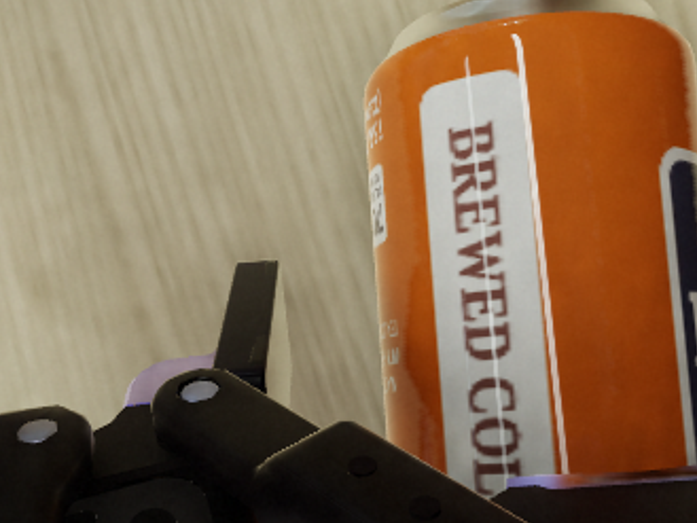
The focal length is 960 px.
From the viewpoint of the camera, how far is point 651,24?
0.149 m

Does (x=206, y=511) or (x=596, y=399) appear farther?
(x=596, y=399)

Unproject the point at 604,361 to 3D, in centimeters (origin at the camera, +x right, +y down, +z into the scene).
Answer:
(3.7, 1.4, 13.7)

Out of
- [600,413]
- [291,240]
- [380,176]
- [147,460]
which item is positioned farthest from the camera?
[291,240]

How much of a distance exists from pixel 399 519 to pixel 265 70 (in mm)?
137

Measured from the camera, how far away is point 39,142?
0.204 m

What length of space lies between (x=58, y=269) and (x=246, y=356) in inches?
3.45

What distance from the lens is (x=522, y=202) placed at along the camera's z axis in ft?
0.462

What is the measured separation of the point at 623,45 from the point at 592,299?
39 mm

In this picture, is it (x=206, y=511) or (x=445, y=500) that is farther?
(x=206, y=511)

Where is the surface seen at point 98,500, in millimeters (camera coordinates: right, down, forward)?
(-28, 27, 109)

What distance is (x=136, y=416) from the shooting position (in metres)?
0.121

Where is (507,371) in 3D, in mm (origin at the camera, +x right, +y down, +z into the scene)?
(23, 16, 139)

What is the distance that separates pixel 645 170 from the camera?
143mm

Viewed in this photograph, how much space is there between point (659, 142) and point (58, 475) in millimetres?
98

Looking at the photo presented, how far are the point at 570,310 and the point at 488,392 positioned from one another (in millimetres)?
17

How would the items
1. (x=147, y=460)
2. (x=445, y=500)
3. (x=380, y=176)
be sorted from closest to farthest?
(x=445, y=500) → (x=147, y=460) → (x=380, y=176)

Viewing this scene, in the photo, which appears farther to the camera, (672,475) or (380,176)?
(380,176)

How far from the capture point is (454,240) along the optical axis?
14.5 centimetres

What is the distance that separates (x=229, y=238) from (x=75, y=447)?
0.319 ft

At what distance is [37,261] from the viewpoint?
7.90 inches

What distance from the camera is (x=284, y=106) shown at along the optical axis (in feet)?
0.667

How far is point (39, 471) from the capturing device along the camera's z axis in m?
0.102
